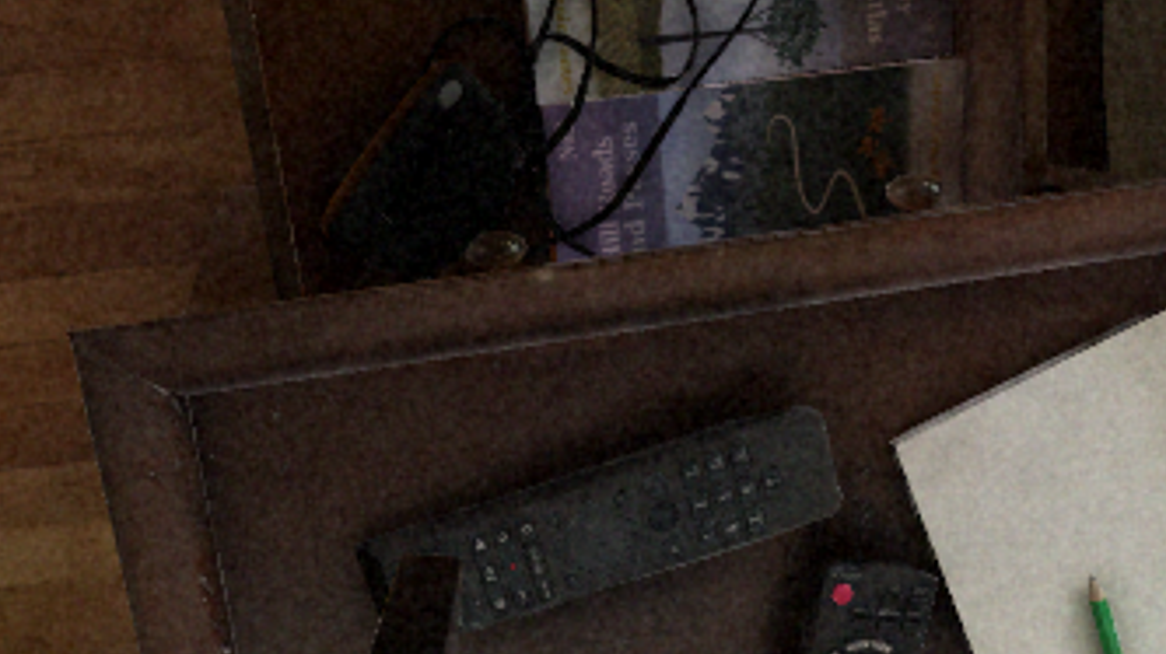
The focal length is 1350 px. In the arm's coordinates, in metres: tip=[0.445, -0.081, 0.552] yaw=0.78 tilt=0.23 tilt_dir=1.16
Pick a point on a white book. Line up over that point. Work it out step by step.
White book: pixel (1080, 473)
Where the gripper would land: (407, 194)
Offset right in the image ~ 0.258 m
Offset up in the image ~ -0.078 m
Image right, in the arm's axes = (cos(yaw), sin(yaw)) = (cos(0.78), sin(0.78)) = (0.711, 0.703)
Image up, in the arm's axes = (-sin(yaw), cos(yaw)) = (-0.703, 0.711)
Move = offset right * image right + offset up * image up = 0.258 * (0.711, 0.703) + (-0.078) * (-0.703, 0.711) = (0.238, 0.126) m
Target = tip + move = (0.445, -0.081) + (0.238, 0.126) = (0.683, 0.045) m
Length of the move = sqrt(0.238**2 + 0.126**2) = 0.269 m
Already lined up (within 0.02 m)? 0.269 >= 0.02, so no
